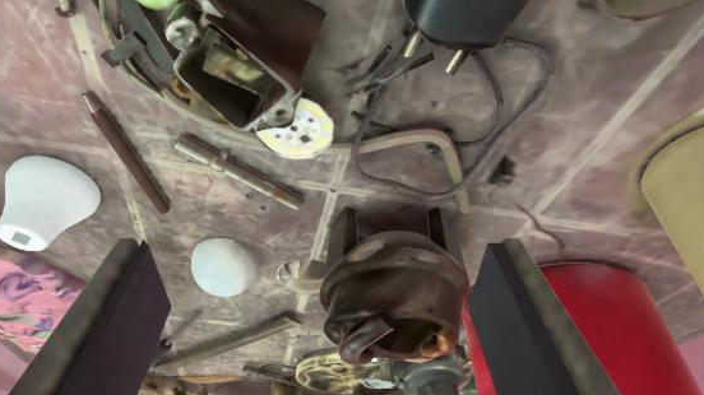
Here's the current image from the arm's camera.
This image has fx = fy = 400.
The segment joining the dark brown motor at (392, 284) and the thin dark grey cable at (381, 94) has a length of eleven centimetres.
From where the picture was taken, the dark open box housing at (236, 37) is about fourteen centimetres away.
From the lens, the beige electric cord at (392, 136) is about twenty-three centimetres away.
